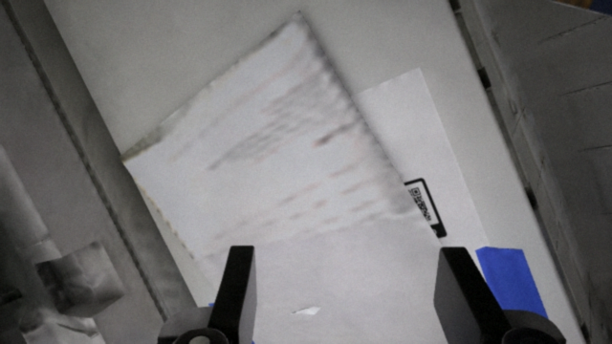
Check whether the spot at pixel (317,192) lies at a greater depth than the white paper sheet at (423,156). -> yes
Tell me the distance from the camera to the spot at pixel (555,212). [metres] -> I'd estimate 0.333 m.
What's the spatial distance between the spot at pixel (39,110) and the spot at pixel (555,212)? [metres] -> Roughly 0.387 m.
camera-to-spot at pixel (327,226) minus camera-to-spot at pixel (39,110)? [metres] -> -0.053 m, approximately.
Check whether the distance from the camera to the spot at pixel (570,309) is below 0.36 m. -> yes
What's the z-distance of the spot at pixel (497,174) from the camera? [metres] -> Somewhere near 0.238 m.
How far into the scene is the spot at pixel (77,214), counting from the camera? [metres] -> I'd estimate 0.354 m.
